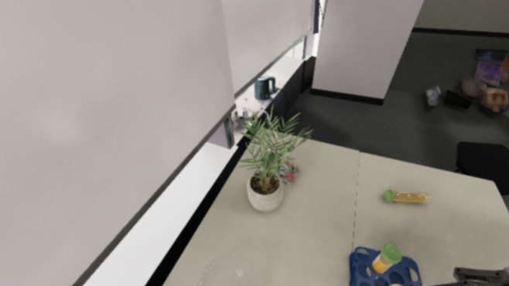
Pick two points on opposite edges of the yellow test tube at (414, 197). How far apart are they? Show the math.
Real size ≈ 10.2 cm
Edge pixels: (394, 196), (430, 198)
Size in the image = √((430 − 394)² + (198 − 196)²) = 36 px
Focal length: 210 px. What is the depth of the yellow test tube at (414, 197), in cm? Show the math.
Distance from the camera = focal length × real size ÷ size in the image = 210 × 10.2 ÷ 36 = 59.5 cm
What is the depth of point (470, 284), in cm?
35.4
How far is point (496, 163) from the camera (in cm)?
117.0
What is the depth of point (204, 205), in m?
1.143
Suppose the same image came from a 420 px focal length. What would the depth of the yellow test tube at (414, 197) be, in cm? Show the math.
Distance from the camera = focal length × real size ÷ size in the image = 420 × 10.2 ÷ 36 = 119.0 cm
